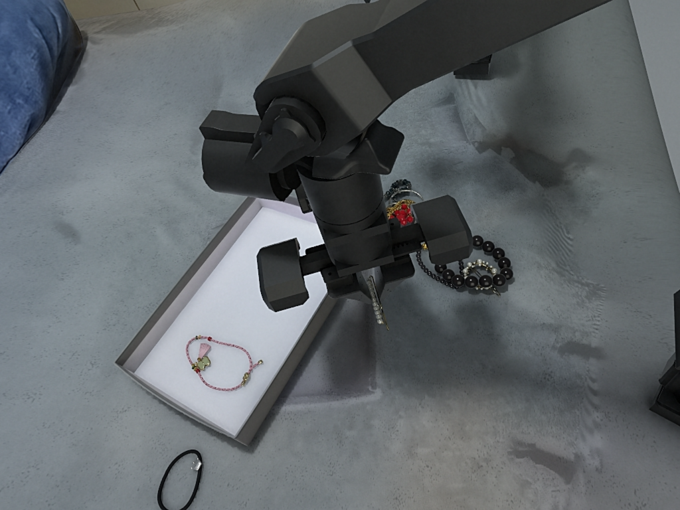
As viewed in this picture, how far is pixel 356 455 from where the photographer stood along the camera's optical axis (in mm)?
471

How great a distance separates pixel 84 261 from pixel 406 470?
1.901ft

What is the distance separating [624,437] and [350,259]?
30.5 centimetres

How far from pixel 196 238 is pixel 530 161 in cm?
50.8

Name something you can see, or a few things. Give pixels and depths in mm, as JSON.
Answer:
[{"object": "large black bead bracelet", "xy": [502, 264], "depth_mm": 551}, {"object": "black hair tie", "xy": [197, 465], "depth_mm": 494}, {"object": "pink cord bracelet", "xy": [200, 364], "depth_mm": 564}]

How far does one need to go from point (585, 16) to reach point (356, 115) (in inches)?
32.05

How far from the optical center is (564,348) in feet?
1.600

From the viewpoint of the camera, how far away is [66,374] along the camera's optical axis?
0.609m

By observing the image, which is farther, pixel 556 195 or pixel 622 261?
pixel 556 195

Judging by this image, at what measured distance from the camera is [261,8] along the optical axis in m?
1.099

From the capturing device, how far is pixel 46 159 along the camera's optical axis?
0.932m

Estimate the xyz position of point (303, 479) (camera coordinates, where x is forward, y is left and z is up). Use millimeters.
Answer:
(469, 37, -229)

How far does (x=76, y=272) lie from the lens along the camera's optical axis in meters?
0.715

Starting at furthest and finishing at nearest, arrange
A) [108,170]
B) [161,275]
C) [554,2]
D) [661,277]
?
[108,170]
[161,275]
[661,277]
[554,2]

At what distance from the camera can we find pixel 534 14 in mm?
186

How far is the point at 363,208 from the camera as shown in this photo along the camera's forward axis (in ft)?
1.086

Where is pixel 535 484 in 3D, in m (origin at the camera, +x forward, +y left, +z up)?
(0.423, -0.180, -0.211)

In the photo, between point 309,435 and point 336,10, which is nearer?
point 336,10
